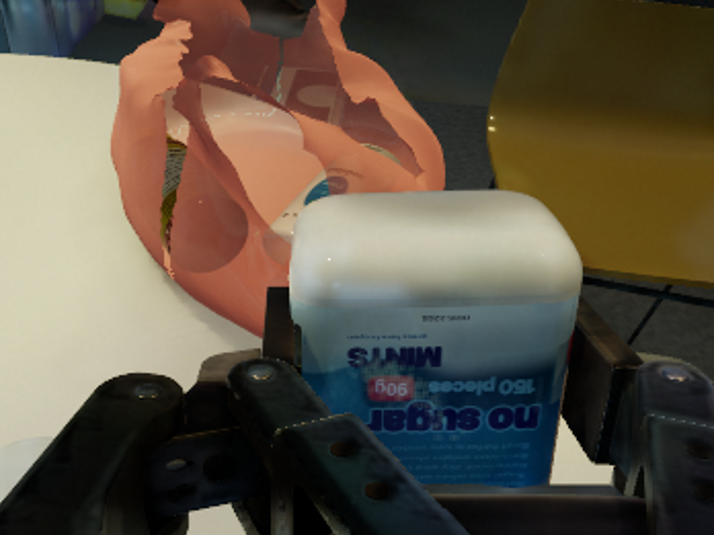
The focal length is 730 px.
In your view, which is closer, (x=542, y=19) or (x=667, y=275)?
(x=667, y=275)

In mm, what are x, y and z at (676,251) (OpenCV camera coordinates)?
(454, -23, 1073)

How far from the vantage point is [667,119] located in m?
1.282

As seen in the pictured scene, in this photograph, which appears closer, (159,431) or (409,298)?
(159,431)

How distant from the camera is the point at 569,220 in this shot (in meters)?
1.099

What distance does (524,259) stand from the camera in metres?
0.137

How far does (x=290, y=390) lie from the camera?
115mm

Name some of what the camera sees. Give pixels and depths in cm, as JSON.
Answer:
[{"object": "orange plastic bag", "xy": [232, 183], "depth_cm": 29.5}, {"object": "yellow chair", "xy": [659, 89], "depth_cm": 126.2}]

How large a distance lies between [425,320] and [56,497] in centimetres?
7.4

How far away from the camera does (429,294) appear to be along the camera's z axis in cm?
13.6

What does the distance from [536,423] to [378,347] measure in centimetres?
3.8

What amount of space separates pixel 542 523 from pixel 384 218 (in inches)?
2.83

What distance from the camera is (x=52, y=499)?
8.7 cm

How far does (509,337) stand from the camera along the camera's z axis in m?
0.141

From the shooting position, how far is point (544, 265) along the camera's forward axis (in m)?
0.137

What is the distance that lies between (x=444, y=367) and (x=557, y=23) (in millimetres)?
1181

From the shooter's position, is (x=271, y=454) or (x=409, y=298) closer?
(x=271, y=454)

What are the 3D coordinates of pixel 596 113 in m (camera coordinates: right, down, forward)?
(0.408, -0.263, 1.282)
